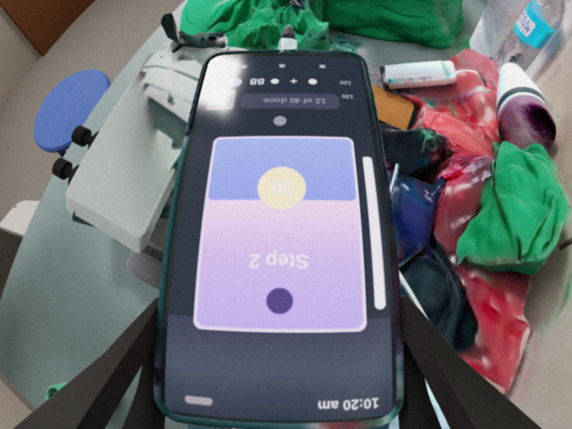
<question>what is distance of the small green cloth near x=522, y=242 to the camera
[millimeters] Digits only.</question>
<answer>209</answer>
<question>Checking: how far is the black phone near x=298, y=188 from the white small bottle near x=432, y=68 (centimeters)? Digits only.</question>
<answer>39.8</answer>
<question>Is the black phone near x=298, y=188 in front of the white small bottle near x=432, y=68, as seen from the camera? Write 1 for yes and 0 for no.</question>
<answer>1</answer>
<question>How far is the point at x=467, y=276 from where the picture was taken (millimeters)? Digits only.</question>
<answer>247</answer>
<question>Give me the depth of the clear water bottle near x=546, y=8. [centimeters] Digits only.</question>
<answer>27.0</answer>
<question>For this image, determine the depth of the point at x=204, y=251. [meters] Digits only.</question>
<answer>0.104</answer>
